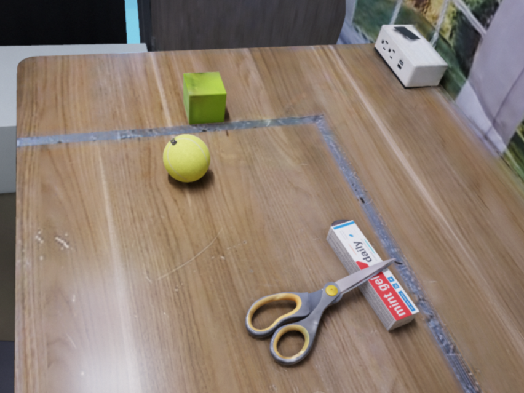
<question>what is distance of the green cube to the camera
A) 0.689 m
B) 0.363 m</question>
<answer>A)</answer>
<question>Set the gripper width for the yellow-green ball: how wide is it?
A) 0.037 m
B) 0.107 m
C) 0.184 m
D) 0.063 m</question>
<answer>D)</answer>
<question>Does the white box at (x=414, y=50) measure less than 0.06 m from side to side?
A) No
B) Yes</question>
<answer>A)</answer>
